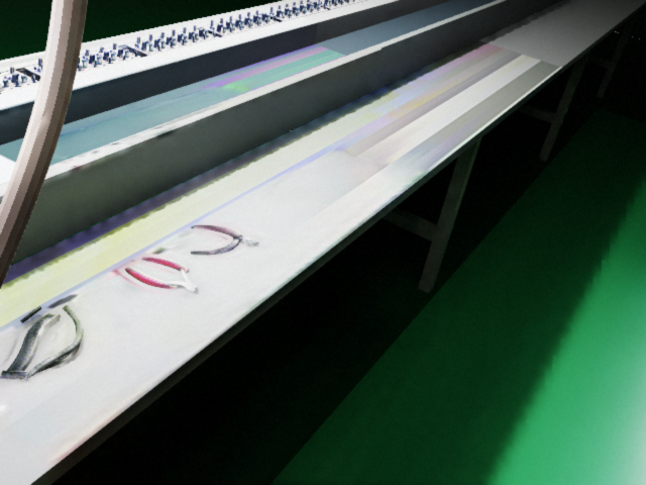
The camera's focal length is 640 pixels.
Operator: Distance from the red side cutters located at (143, 278) to the open side cutters located at (230, 231)? Answer in inches.
Robot: 7
Operator: I'm trying to figure out if the hose located at (13, 228) or the circuit board panel located at (101, 56) is closer to the camera. Which?
Robot: hose
Operator: Does pixel (515, 103) lie farther from the camera than the red side cutters located at (143, 278)? (yes/no)
Robot: Yes
Operator: how far away is the open side cutters located at (230, 231) from the camera in this shot
Answer in inches.
Robot: 41
Operator: Please tell me the depth of pixel (154, 193) as seen from the camera. Answer in inches.
Robot: 43
Operator: Which is at a greater distance from the camera, pixel (517, 472) or pixel (113, 74)?
Robot: pixel (517, 472)
Operator: depth from camera for pixel (428, 160)
Answer in inches.
Robot: 55
